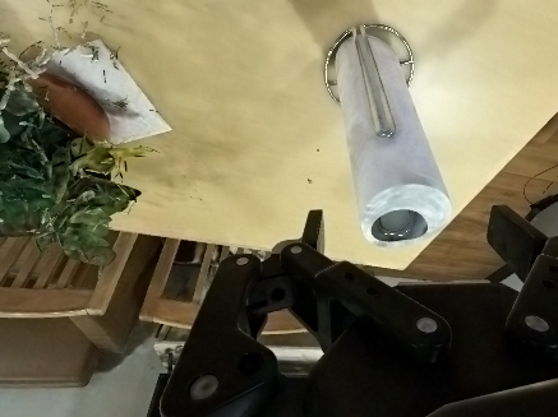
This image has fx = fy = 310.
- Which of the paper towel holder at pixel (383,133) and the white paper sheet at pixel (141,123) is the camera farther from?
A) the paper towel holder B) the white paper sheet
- B
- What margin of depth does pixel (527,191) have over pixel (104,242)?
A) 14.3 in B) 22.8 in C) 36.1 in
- C
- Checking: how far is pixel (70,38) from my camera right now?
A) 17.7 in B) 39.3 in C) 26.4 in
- A
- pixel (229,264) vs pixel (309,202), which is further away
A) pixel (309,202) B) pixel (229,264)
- A
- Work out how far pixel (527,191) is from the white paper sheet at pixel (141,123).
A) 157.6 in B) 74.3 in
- B
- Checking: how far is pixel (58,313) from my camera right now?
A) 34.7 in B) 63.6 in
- A
